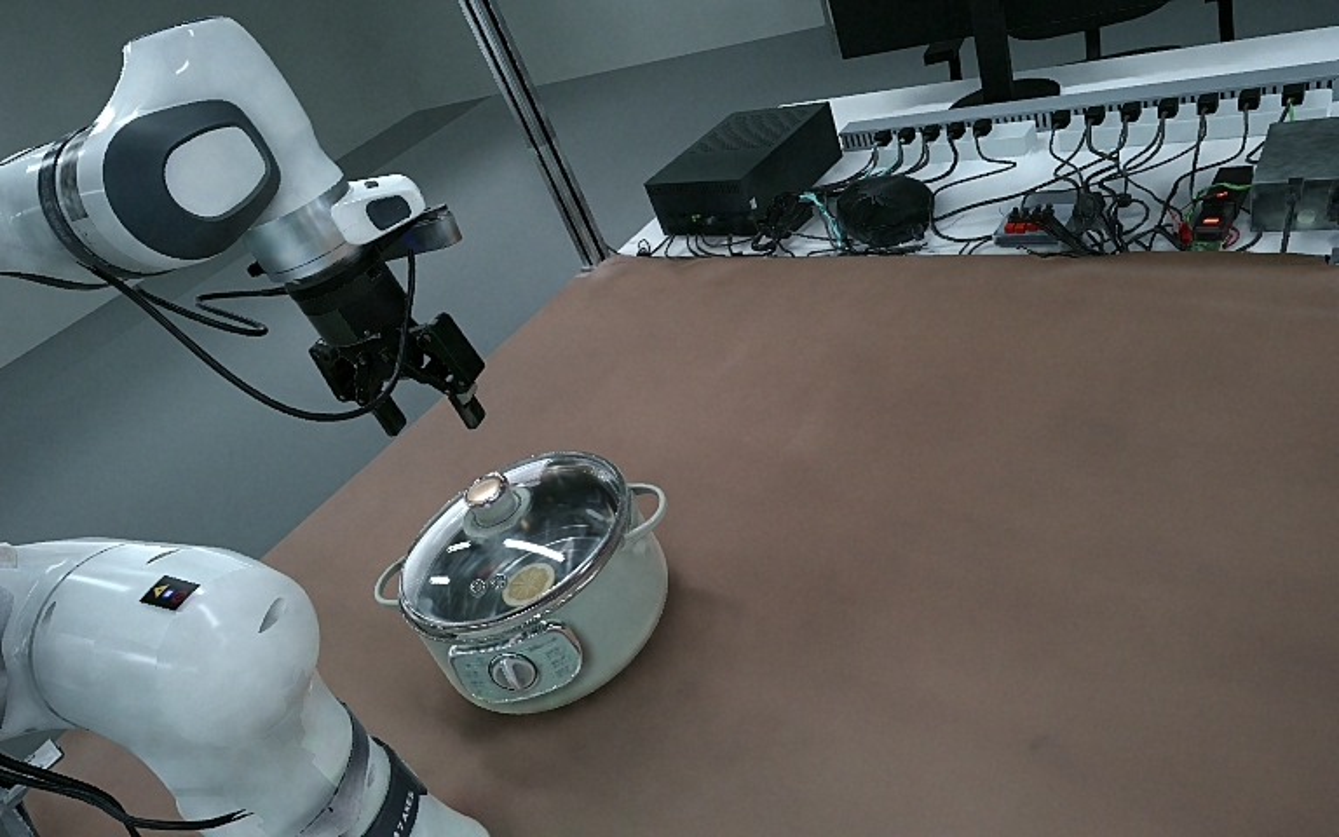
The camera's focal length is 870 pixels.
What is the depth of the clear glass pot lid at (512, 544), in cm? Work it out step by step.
Physical size ≈ 23.5 cm
Edge pixels: (401, 600), (627, 487)
Size in pixels = √((627 − 401)² + (600 − 487)²) = 253 px
Depth = focal length × physical size / size in pixels = 870 × 23.5 / 253 = 80.8 cm
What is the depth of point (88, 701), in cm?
44.5
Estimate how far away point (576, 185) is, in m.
1.56
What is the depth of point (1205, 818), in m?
0.56
